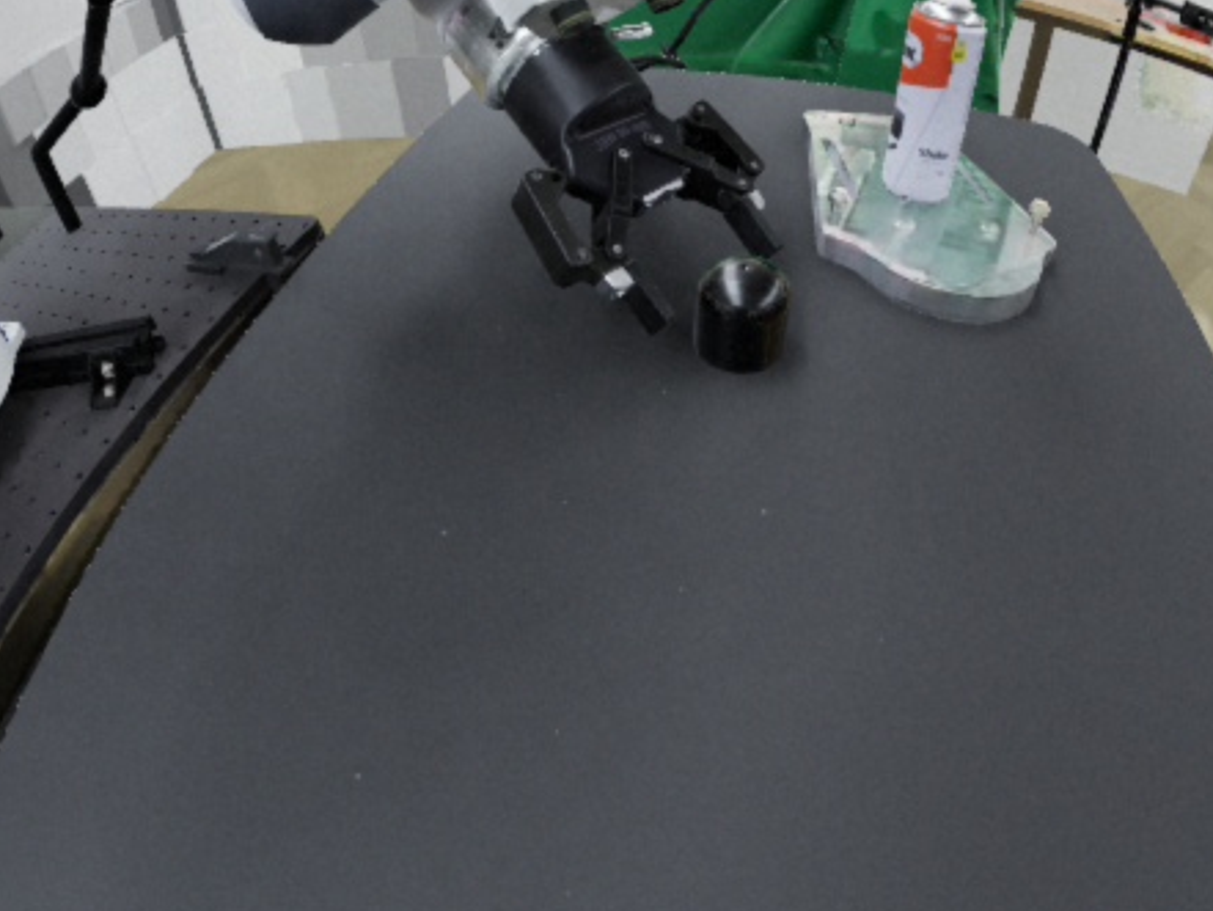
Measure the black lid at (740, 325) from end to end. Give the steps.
Actual size ~ 6.6 cm
Opposite edges: (737, 373), (747, 253)
Size in the image = sqrt((747 - 737)**2 + (373 - 253)**2) = 120 px
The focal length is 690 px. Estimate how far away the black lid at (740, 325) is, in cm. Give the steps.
Depth = focal length * actual size / size in the image = 690 * 6.6 / 120 = 38.0 cm
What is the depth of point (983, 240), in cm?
43.9
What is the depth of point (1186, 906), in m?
0.176
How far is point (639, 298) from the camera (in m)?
0.349
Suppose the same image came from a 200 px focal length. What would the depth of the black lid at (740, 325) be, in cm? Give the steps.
Depth = focal length * actual size / size in the image = 200 * 6.6 / 120 = 11.0 cm
